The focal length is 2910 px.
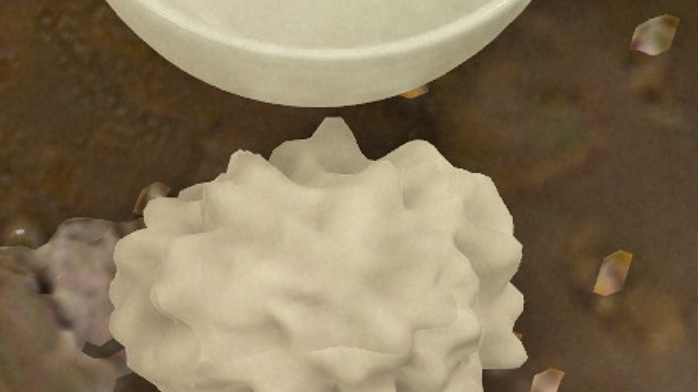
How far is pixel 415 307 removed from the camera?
0.53 metres

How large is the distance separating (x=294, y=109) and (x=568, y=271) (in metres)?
0.07

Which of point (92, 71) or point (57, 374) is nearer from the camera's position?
point (57, 374)

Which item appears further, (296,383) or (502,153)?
(502,153)

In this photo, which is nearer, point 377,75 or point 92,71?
point 377,75

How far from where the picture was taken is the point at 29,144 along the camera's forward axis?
1.919 ft

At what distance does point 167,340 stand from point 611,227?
0.330ft

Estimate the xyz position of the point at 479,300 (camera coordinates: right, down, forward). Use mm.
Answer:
(25, 20, 546)

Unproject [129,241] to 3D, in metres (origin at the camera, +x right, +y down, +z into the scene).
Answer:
(-0.041, 0.009, 0.549)

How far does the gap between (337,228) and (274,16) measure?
72mm

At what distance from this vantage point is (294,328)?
0.53 metres

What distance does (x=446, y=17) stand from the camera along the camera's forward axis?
591mm

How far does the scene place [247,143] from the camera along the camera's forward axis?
1.927ft

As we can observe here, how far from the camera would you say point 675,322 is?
57.4 centimetres

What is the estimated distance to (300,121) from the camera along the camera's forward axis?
0.59 metres

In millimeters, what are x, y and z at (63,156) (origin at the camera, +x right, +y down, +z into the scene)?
(-57, -8, 584)

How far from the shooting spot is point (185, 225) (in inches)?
21.65

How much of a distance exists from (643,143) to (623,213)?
0.055ft

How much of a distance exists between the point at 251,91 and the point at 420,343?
0.06 metres

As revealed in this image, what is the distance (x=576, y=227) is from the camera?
58.3 centimetres
